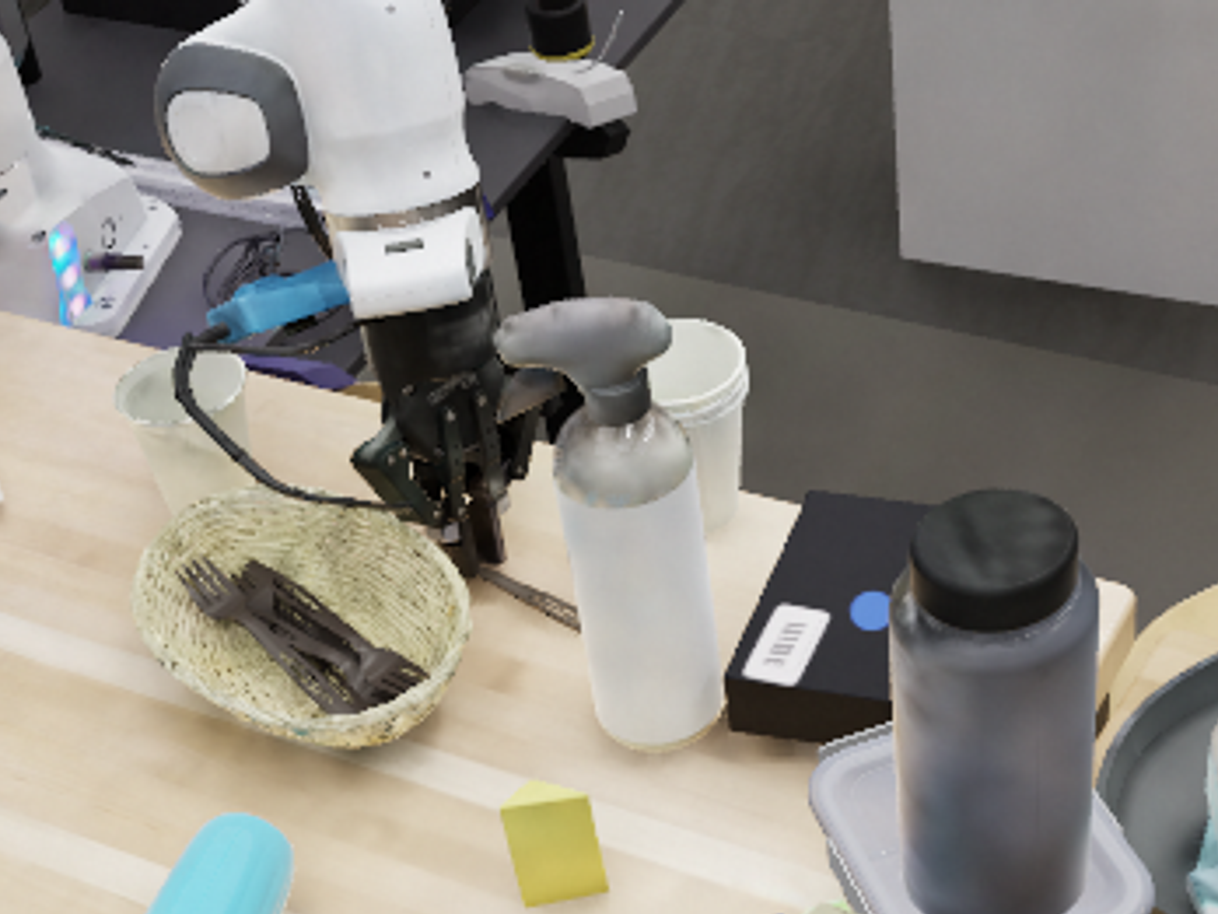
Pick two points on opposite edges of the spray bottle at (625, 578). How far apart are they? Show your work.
Actual size ≈ 7.0 cm
Opposite edges: (574, 585), (710, 567)
Size in the image = sqrt((710 - 574)^2 + (585 - 567)^2) = 137 px
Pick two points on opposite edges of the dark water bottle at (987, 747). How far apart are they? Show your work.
Actual size ≈ 8.6 cm
Opposite edges: (893, 747), (1095, 747)
Size in the image = 1095 - 893 = 202 px
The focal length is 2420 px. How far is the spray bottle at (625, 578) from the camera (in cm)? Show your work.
Depth = focal length * actual size / size in the image = 2420 * 7.0 / 137 = 123.6 cm
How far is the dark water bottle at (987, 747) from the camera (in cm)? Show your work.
Depth = focal length * actual size / size in the image = 2420 * 8.6 / 202 = 103.0 cm
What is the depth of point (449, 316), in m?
1.32
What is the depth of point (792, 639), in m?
1.26
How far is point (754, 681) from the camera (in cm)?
124.5
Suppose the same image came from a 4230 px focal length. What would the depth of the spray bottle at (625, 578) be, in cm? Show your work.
Depth = focal length * actual size / size in the image = 4230 * 7.0 / 137 = 216.1 cm
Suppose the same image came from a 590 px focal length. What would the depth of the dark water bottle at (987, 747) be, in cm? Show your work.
Depth = focal length * actual size / size in the image = 590 * 8.6 / 202 = 25.1 cm
